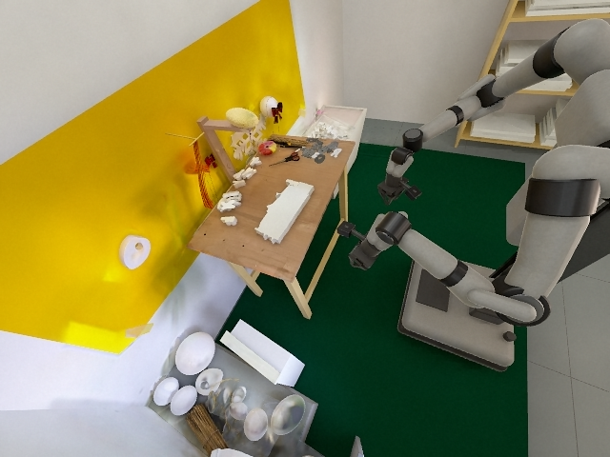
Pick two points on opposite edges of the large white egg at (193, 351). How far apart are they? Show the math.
Physical size ≈ 16.9 cm
Opposite edges: (183, 341), (207, 365)
Apparent size = √((207 - 183)² + (365 - 341)²) = 34 px
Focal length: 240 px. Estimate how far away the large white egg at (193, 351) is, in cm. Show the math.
Distance = focal length · physical size / apparent size = 240 · 16.9 / 34 = 119.3 cm
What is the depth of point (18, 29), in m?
0.525
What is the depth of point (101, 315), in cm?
83.4
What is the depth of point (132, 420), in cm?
95.1
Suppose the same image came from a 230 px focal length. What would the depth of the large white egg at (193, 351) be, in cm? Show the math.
Distance = focal length · physical size / apparent size = 230 · 16.9 / 34 = 114.3 cm
